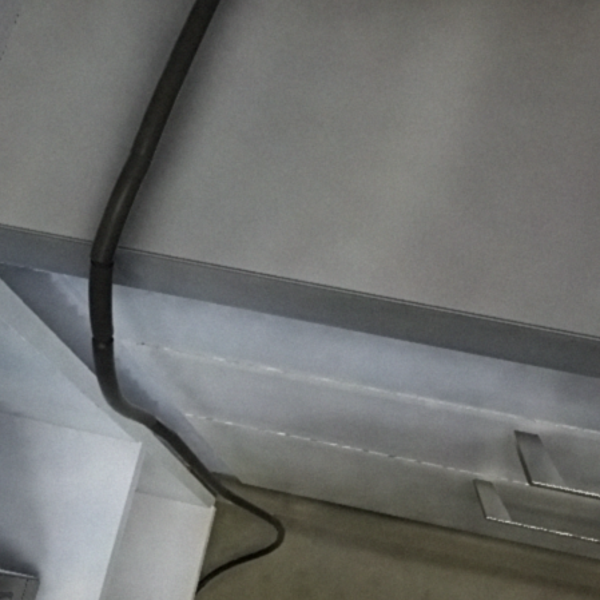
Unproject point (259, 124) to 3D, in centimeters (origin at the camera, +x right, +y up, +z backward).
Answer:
(-1.5, 6.4, -31.8)

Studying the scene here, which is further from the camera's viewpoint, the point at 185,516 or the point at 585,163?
the point at 185,516

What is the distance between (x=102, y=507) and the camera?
26.72 inches

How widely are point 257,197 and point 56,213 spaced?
7.2cm

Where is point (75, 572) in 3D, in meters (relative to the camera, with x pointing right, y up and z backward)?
(-0.173, -0.210, -0.662)

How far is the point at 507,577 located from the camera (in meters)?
1.117

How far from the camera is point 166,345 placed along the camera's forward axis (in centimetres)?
53.5

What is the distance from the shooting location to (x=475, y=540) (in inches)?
44.37

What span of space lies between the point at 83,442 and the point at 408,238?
0.473m

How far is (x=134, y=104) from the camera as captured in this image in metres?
0.324

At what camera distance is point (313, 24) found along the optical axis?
0.333 m

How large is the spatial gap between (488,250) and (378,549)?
36.04 inches

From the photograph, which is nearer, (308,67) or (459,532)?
(308,67)

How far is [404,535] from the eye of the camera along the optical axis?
1.136 meters

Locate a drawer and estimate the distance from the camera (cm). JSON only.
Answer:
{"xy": [361, 414], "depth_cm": 59.4}

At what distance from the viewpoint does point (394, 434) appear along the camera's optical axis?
632 mm

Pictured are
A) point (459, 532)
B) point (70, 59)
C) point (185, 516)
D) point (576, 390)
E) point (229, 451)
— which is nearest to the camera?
point (70, 59)

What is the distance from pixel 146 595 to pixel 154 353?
559 mm
